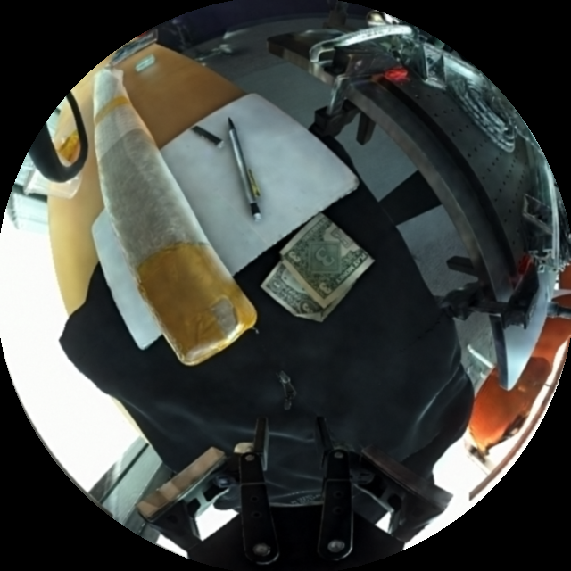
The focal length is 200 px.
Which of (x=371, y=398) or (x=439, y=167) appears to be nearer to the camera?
(x=439, y=167)

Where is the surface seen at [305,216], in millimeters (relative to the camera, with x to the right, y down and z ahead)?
(18, -63, 174)

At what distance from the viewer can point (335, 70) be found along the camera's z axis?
0.293 ft

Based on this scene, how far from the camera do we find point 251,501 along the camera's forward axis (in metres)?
0.047

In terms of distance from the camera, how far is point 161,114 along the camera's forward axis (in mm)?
193

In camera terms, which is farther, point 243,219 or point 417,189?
point 417,189

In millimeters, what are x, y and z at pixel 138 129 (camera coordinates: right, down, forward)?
(-157, -166, 125)

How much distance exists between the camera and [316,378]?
19.1 centimetres

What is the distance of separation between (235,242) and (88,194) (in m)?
0.310

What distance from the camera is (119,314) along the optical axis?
0.188 m

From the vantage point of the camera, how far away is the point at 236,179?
177mm

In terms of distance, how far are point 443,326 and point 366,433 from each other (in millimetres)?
153

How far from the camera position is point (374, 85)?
0.377 feet

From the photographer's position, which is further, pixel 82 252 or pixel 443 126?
pixel 82 252

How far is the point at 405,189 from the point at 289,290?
33.8 centimetres

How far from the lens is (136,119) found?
0.419ft

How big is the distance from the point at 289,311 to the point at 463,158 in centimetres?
23.0
